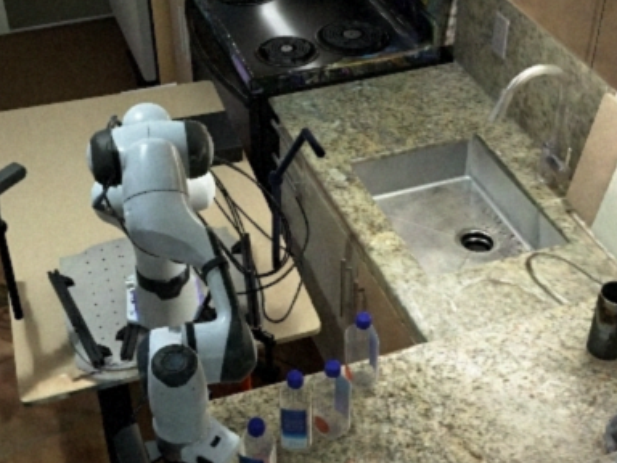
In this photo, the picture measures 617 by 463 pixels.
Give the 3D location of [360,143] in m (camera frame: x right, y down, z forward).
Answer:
(0.145, -0.242, 2.729)

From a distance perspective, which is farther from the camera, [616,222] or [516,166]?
[516,166]

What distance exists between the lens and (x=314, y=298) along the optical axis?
303.7cm

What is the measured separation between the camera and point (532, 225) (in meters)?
2.566

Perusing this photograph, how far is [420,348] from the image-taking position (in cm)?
210.7

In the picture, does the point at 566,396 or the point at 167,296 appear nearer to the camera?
the point at 566,396

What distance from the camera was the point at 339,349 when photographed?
2.887 metres

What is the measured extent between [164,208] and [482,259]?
4.029ft

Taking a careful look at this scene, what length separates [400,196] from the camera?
9.134ft

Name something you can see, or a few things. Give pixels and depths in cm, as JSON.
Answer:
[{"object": "bottle", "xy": [336, 418], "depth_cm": 186.9}, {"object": "black cup", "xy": [609, 320], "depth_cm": 200.4}, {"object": "board", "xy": [590, 187], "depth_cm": 242.3}]

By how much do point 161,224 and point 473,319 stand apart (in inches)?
34.84

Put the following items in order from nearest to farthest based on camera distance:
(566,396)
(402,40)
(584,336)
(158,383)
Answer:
(158,383)
(566,396)
(584,336)
(402,40)

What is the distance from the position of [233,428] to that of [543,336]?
0.704 m

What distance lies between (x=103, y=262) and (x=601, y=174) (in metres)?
1.235

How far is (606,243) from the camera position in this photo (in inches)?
93.03

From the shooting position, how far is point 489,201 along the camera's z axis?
108.70 inches

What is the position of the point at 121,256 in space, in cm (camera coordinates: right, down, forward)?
(-46.8, 6.2, 245.7)

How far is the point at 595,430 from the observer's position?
192.9 cm
